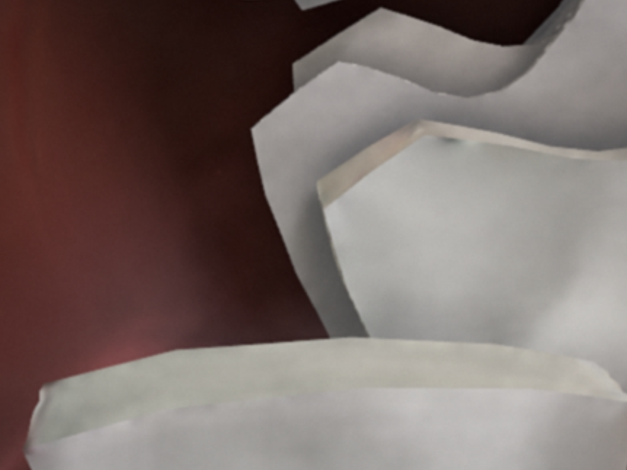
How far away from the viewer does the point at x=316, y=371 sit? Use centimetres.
9.4 cm
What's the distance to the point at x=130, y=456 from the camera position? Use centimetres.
9.4 cm
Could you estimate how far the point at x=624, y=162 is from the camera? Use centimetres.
11.4 cm
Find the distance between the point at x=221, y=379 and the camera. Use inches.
3.7 in
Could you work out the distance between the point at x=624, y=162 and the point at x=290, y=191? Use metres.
0.068 m
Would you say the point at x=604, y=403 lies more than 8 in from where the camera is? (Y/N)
N
